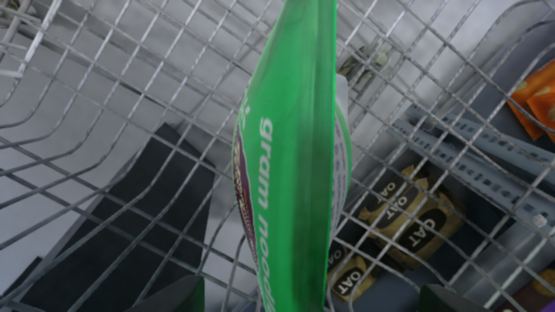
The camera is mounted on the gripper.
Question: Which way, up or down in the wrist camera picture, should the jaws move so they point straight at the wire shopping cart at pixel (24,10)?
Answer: Up, in the image.

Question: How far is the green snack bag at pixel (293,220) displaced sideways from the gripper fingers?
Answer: 0.3 centimeters left.

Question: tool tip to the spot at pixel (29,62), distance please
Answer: About 37.9 centimeters.

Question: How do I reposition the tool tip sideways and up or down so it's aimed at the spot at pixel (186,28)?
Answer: 9.0 centimeters left and 9.1 centimeters up should do it.

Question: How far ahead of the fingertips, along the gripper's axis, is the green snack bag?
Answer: Approx. 3.8 centimeters.

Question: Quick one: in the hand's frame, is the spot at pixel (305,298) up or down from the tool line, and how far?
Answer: The gripper's vertical error to the spot at pixel (305,298), expressed in its own frame, is 1.2 centimeters down.

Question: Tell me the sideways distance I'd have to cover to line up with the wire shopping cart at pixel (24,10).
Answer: Close to 23.2 centimeters left.

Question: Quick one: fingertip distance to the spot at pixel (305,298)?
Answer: Something like 2.6 centimeters.

